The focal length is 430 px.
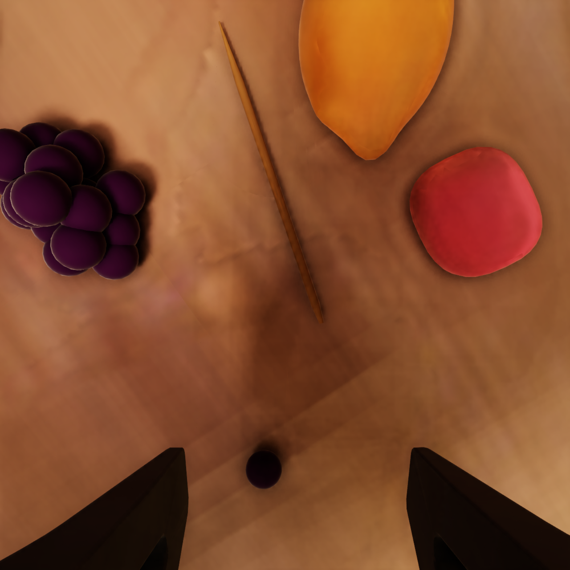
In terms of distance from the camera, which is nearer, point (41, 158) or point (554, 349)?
point (41, 158)

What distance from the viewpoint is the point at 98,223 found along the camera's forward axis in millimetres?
90

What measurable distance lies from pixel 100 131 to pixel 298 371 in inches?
2.97

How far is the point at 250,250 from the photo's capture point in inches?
4.17

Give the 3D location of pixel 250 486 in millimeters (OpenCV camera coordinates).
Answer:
(-9, 54, 114)

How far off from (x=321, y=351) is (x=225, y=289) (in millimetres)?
29

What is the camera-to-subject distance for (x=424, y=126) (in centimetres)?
10.3

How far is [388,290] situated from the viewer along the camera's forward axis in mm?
108

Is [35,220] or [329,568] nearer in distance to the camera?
[35,220]

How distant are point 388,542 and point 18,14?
16.0 cm

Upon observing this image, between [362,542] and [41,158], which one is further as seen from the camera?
[362,542]

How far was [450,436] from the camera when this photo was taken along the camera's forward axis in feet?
0.37

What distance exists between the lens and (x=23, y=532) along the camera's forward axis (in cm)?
11.4

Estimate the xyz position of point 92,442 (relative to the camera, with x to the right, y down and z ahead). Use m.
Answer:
(-0.050, 0.041, 0.112)

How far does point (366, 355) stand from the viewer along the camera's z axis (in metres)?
0.11

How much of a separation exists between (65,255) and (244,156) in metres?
0.04

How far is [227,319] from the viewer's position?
4.25 inches
